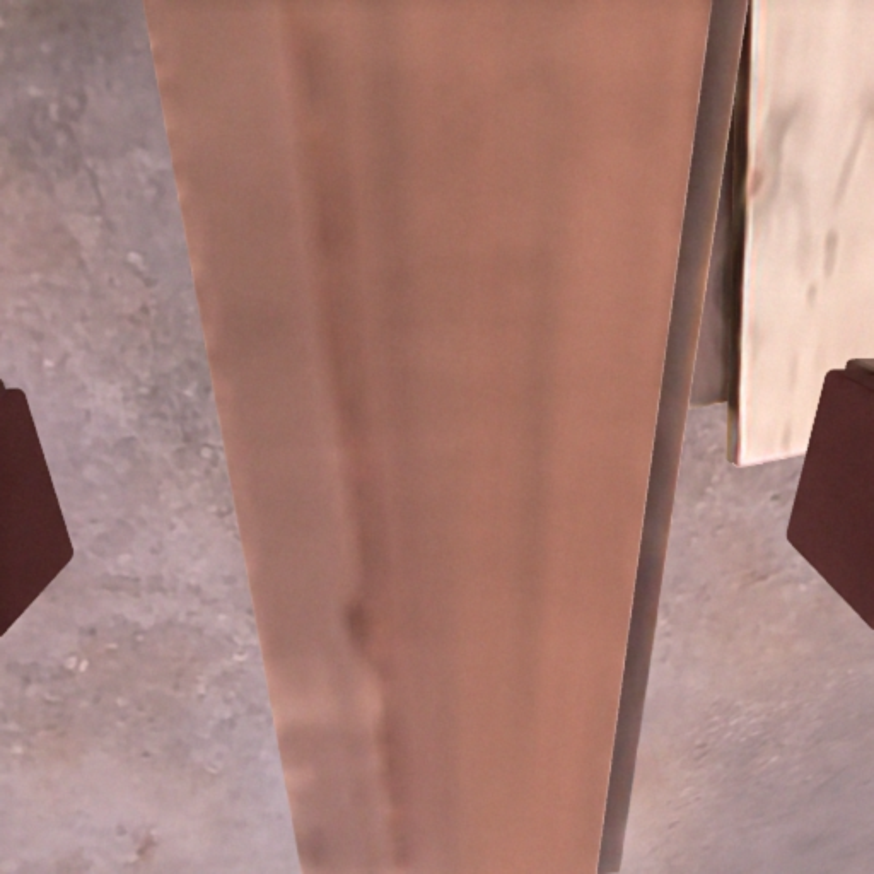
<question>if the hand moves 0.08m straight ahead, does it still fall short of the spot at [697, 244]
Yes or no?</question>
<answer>No</answer>
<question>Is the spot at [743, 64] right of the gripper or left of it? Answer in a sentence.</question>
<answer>For alignment with the spot at [743, 64], the direction of travel is right.</answer>
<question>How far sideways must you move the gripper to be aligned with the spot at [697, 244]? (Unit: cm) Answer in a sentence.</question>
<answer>The TCP must translate sideways to align with the spot at [697, 244], by 4.6cm right.</answer>
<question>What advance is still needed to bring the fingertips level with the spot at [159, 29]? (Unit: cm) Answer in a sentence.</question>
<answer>The spot at [159, 29] lies ahead of the gripper tips, along the gripper axis, by 2.2cm.</answer>
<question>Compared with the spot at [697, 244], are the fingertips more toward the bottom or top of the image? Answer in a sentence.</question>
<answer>The fingertips are closer to the bottom edge than the spot at [697, 244].</answer>
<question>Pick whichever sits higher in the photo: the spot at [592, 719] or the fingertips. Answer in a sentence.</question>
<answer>In the photo, the fingertips appear higher than the spot at [592, 719].</answer>
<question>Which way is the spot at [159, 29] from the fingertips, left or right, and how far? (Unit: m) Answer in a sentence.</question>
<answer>Laterally, the spot at [159, 29] lies away from the gripper tips by 0.033m left.</answer>
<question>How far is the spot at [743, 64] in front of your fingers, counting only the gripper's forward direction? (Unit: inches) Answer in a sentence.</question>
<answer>Projected onto the approach axis, the distance from the fingertips to the spot at [743, 64] comes to 9.1in.</answer>
